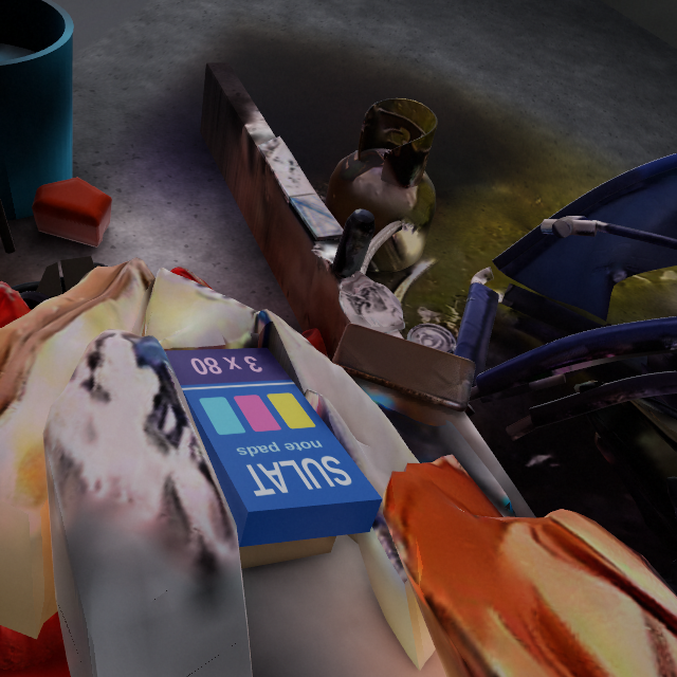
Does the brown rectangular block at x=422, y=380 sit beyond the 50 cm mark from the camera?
Yep
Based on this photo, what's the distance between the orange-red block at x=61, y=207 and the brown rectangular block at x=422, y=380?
102.0 cm
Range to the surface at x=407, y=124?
162.2 cm
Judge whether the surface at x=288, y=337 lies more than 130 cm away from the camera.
Nope
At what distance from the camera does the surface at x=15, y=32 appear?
162.5 cm
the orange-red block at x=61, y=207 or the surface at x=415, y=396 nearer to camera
The surface at x=415, y=396
